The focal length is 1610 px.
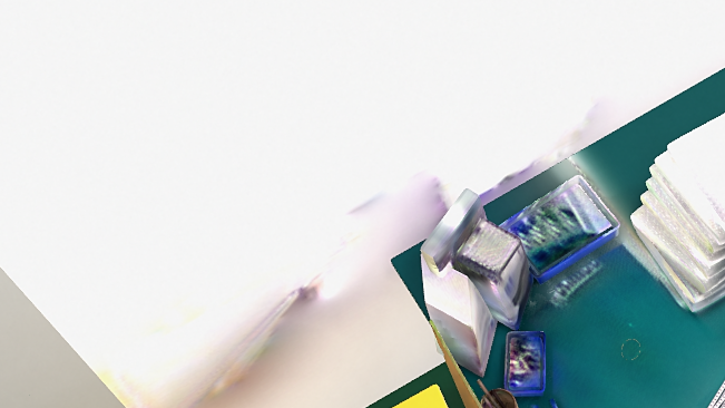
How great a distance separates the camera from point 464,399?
4334 millimetres

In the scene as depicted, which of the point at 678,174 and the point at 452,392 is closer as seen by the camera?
the point at 678,174

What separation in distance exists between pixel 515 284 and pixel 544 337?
0.495 ft

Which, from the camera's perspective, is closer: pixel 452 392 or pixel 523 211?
pixel 523 211

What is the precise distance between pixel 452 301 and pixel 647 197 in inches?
21.98

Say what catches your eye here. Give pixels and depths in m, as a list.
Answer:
- blue parts bin [570, 182]: 4.276 m
- white carton [450, 300]: 4.041 m
- grey upright block [508, 291]: 4.080 m

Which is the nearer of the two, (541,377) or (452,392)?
(541,377)

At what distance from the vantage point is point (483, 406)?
13.200 feet

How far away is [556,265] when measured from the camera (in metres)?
4.16

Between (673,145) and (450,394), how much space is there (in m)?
1.32

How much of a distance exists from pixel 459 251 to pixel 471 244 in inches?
1.41

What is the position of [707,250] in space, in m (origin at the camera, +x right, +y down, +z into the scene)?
(0.839, 0.112, 3.926)

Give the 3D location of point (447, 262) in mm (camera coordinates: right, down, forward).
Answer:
(213, 147, 4055)

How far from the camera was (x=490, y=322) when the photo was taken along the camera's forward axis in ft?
13.64

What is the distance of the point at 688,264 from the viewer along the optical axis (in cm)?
399.1

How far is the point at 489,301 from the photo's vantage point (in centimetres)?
411.7

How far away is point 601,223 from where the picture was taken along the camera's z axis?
4194 millimetres

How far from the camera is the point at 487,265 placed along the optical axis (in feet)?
13.26
